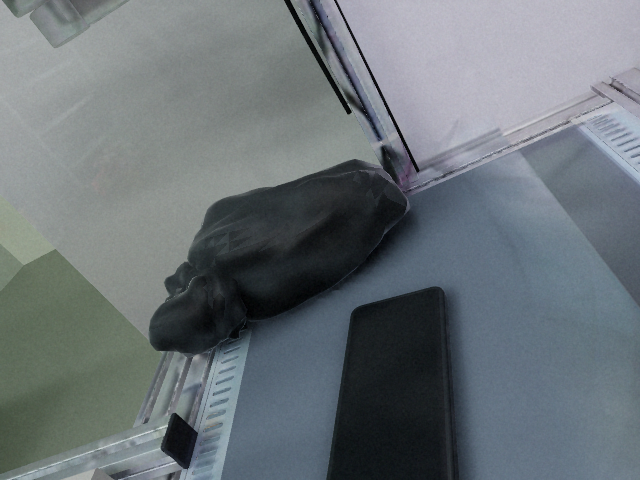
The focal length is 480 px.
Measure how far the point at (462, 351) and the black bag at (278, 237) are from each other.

about 17.9 cm

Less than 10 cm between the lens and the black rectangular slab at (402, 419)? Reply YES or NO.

NO

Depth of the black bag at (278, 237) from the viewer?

about 41.4 cm

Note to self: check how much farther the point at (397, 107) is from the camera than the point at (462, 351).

about 20.5 cm

